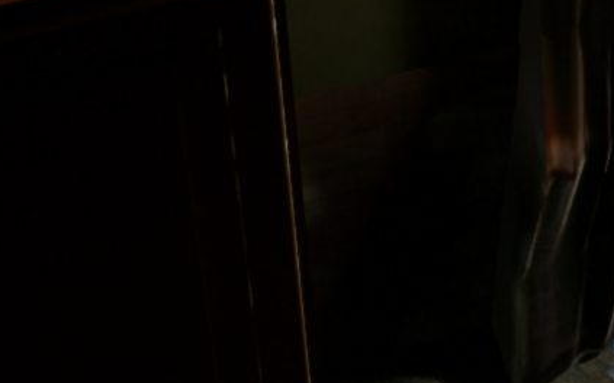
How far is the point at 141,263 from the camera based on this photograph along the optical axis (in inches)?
128.58

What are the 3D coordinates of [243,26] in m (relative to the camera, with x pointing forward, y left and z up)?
(3.021, 0.049, 0.126)

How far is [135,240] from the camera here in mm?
3234

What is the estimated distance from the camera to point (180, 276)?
10.825ft

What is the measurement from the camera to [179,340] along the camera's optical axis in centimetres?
338.5

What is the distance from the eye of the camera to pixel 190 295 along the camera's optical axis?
332.9 centimetres

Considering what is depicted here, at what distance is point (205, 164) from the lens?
3180mm

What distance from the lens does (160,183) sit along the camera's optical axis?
317.4cm

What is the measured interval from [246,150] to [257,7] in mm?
192

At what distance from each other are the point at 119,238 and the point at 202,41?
25.4 centimetres

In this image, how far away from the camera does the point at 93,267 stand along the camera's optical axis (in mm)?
3252

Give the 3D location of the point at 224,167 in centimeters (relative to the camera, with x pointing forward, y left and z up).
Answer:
(318.4, 6.7, 1.9)

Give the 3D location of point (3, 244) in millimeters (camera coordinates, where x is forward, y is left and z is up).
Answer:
(3186, 245, -43)

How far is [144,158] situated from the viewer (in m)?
3.14
